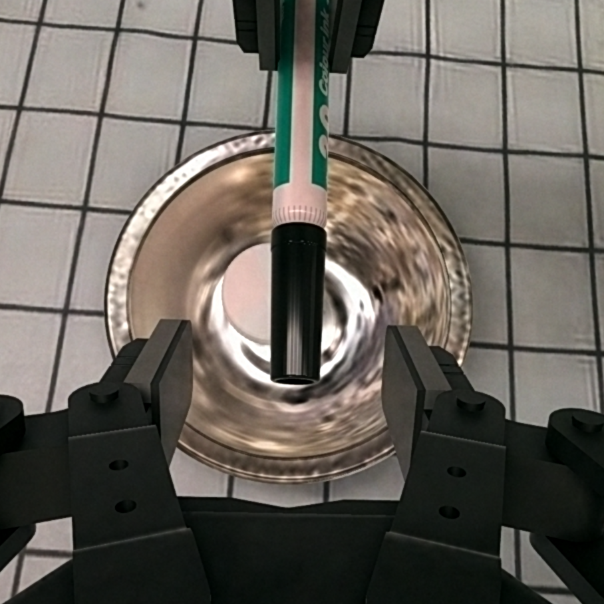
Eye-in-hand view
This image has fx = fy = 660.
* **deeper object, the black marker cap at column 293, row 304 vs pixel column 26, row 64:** pixel column 26, row 64
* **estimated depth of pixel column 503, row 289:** 11.5 inches
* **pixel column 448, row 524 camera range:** 3.0 inches
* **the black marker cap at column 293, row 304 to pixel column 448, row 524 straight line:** 4.2 inches
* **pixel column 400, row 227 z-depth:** 10.5 inches
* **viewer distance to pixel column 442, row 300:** 9.8 inches
